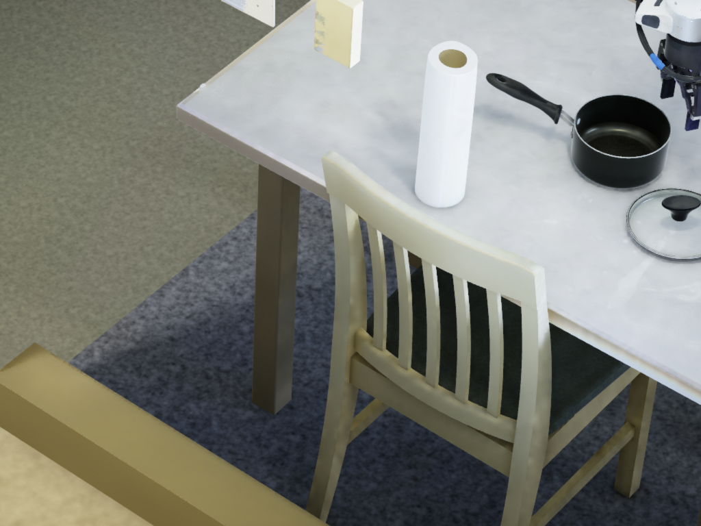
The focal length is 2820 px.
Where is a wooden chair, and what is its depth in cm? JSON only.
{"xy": [532, 391], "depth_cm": 460.3}
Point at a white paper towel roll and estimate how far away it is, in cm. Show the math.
Pixel: (441, 174)
Edge pixels: (421, 121), (471, 126)
Size in the image = sqrt((471 - 421)**2 + (126 - 121)**2) = 50 px
Physical size ~ 8.3 cm
Distance = focal length * physical size / size in the image = 2820 * 8.3 / 50 = 468.1 cm
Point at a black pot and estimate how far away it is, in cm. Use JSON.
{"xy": [619, 141], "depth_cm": 480.0}
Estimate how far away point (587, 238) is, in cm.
462.6
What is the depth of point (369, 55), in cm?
494.5
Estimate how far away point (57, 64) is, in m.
6.07
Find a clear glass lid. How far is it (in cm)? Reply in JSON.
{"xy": [669, 226], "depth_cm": 461.5}
